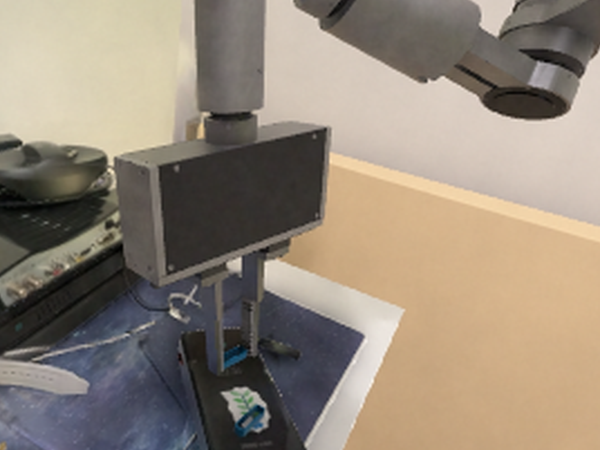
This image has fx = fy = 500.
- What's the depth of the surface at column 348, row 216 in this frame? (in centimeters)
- Approx. 105.7cm
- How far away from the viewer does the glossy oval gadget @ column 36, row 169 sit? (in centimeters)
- Approx. 44.7cm
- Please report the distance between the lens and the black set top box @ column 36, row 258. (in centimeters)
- Approx. 39.3cm
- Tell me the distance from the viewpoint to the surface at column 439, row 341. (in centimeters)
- Approx. 108.9cm
